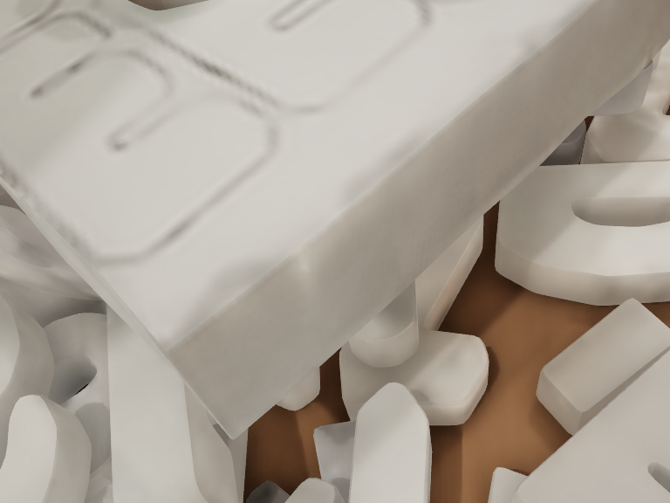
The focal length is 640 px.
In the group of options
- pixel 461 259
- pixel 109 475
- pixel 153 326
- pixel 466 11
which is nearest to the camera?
pixel 153 326

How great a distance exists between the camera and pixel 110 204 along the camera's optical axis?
0.292 ft

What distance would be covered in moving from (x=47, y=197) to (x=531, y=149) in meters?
0.077

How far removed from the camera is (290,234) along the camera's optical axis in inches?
3.16

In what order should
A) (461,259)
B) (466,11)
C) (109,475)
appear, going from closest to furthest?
1. (466,11)
2. (109,475)
3. (461,259)

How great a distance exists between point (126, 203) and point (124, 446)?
4.3 cm

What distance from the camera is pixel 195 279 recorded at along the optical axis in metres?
0.079

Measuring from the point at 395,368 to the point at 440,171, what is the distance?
5.9cm

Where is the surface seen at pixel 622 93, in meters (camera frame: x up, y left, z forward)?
(0.037, -0.067, 0.149)

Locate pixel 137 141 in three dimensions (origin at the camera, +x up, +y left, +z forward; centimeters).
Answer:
(1.6, 3.0, 9.6)

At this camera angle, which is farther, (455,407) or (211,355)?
(455,407)

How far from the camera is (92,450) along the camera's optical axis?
12.4 cm

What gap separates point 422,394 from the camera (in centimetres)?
13.3

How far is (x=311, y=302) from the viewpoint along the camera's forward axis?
87mm

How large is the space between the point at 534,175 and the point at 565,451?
7.7cm

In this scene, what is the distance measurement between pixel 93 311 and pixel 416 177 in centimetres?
10.0

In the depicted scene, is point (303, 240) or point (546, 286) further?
point (546, 286)

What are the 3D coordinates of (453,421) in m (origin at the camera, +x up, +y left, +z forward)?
(-0.037, -0.026, 0.139)

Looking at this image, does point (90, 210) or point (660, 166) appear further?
point (660, 166)

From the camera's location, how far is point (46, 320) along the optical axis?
0.490 feet

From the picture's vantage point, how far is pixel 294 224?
81mm

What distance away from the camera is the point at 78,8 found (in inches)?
4.86

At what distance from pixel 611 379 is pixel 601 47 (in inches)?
2.54
